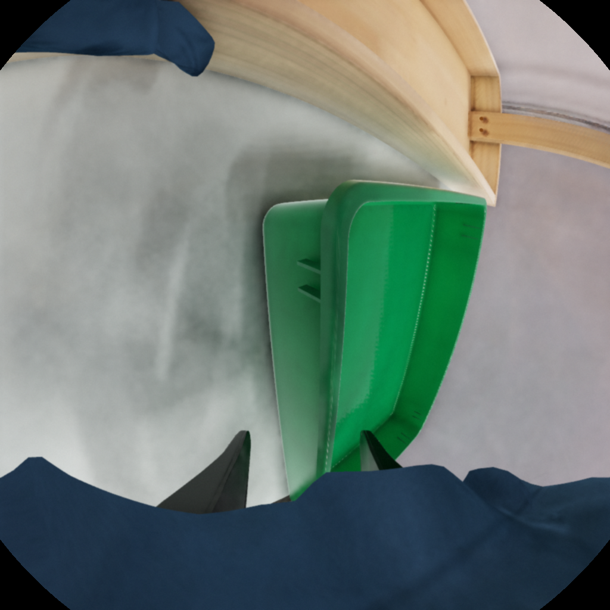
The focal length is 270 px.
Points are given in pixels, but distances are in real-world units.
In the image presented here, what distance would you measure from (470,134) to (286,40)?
14.40 inches

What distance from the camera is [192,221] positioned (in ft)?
0.368

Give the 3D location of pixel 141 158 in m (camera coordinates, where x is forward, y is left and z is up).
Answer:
(0.085, 0.069, 0.062)

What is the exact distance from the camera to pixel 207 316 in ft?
0.442

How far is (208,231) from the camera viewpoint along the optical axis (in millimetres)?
120

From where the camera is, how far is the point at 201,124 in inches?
3.76

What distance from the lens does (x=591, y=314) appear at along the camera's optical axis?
0.226 m

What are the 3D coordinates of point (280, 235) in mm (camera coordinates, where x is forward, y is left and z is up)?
(123, 12, 33)

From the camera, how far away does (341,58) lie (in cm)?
7.2

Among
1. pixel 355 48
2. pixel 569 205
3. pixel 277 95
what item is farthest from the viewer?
pixel 569 205

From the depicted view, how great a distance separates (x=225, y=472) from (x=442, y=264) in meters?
0.299

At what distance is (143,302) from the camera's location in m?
0.109

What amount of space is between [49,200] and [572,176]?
1.945ft

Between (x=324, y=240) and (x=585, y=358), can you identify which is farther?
(x=585, y=358)

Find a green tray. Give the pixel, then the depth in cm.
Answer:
(366, 349), 26.0 cm

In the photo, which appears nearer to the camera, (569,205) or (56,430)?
(56,430)

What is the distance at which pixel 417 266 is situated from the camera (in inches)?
10.99

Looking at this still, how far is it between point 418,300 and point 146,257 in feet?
0.986
